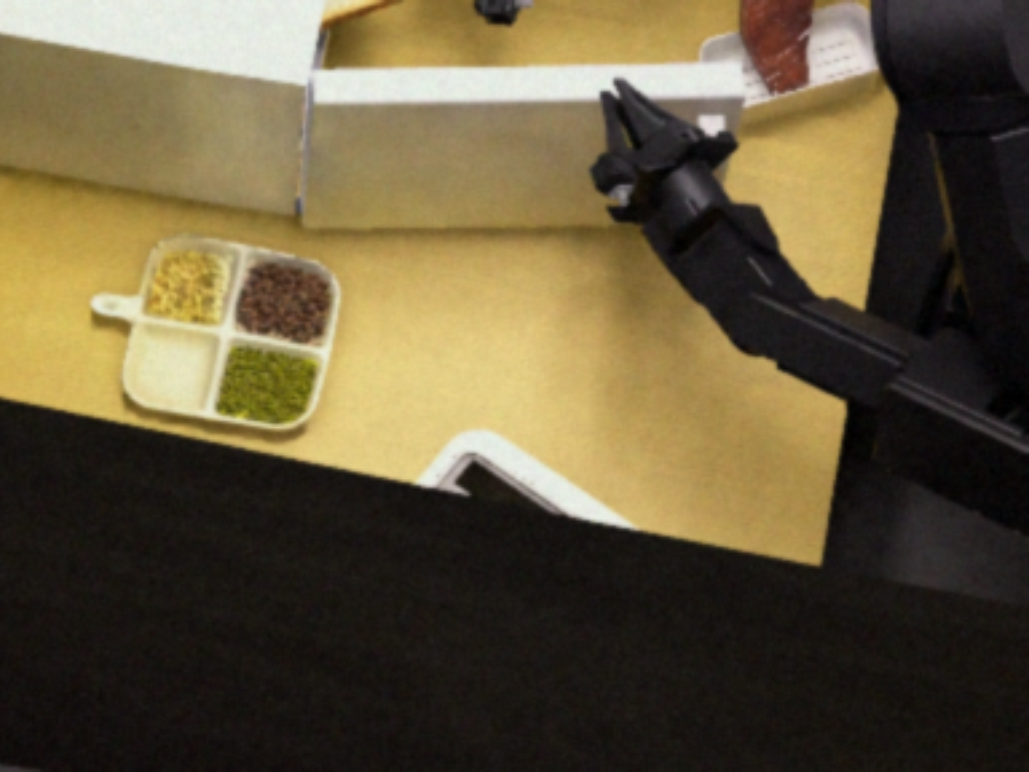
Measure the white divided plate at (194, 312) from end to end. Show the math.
Real size ≈ 20.3 cm
Endpoints: (91, 307), (329, 351)
Size in pixels = √((329 - 91)² + (351 - 307)²) = 242 px
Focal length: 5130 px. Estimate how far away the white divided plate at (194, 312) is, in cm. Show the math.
Distance from the camera = focal length · real size / size in pixels = 5130 · 20.3 / 242 = 430.3 cm
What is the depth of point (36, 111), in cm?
425.6
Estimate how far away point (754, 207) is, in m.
4.046
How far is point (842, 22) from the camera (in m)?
4.437
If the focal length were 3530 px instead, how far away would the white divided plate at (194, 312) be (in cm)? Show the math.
Distance from the camera = focal length · real size / size in pixels = 3530 · 20.3 / 242 = 296.1 cm
